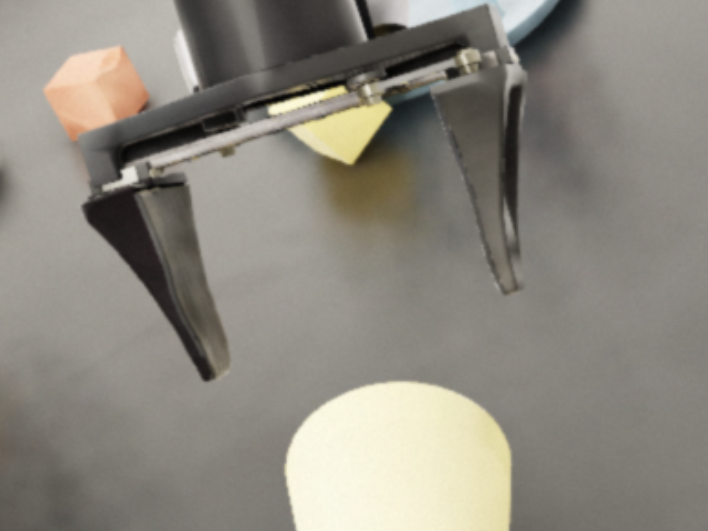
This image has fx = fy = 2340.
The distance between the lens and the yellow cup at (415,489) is 73.0 cm.
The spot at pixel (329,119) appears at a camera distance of 107.2 cm.
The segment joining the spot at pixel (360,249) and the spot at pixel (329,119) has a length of 8.6 cm.
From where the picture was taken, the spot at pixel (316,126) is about 107.0 cm away.
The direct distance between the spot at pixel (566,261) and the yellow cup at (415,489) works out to 22.7 cm.
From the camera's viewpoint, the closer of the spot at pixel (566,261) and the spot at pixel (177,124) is the spot at pixel (177,124).
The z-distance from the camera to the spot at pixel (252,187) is 110.7 cm.
